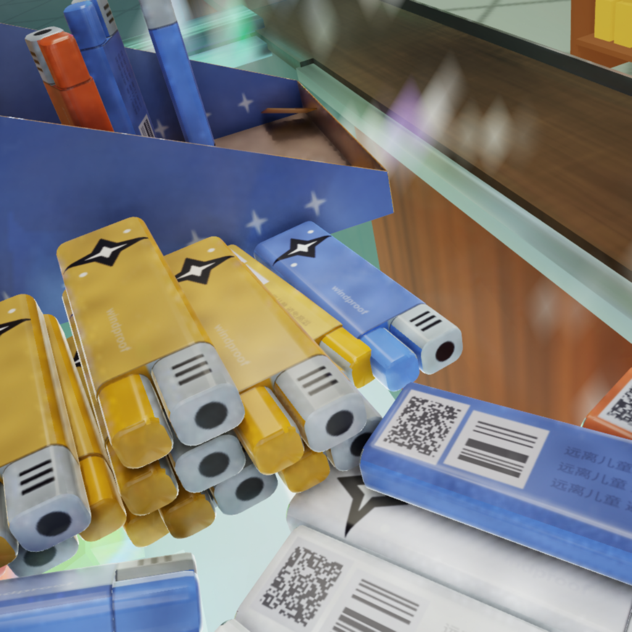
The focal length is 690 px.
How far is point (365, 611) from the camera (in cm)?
12.4
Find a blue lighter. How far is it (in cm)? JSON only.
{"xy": [161, 13], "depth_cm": 26.7}
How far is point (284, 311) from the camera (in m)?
0.16
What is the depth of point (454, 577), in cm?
12.7
